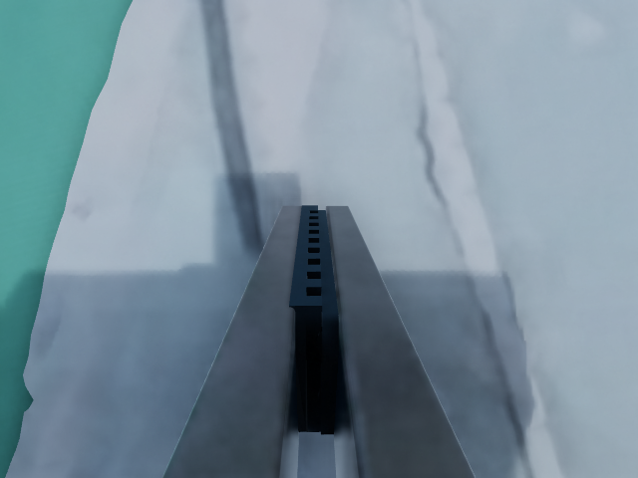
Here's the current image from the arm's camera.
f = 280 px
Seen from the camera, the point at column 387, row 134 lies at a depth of 102 millimetres.
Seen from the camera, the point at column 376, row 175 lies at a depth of 101 millimetres.
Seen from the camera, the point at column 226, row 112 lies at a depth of 104 millimetres.
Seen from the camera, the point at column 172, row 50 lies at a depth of 102 millimetres.
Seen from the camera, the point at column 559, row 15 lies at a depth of 109 millimetres.
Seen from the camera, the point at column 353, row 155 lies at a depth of 101 millimetres.
